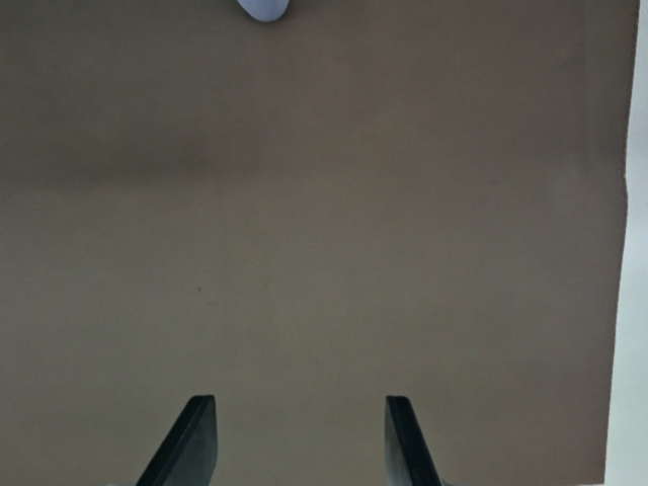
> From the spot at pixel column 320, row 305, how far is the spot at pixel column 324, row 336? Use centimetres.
4.4 centimeters
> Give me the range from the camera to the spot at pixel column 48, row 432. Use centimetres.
46.7 centimeters
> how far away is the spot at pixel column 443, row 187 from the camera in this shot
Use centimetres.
42.8 centimeters
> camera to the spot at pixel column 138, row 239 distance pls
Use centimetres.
43.5 centimeters
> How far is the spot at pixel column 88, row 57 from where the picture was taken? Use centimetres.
40.6 centimeters
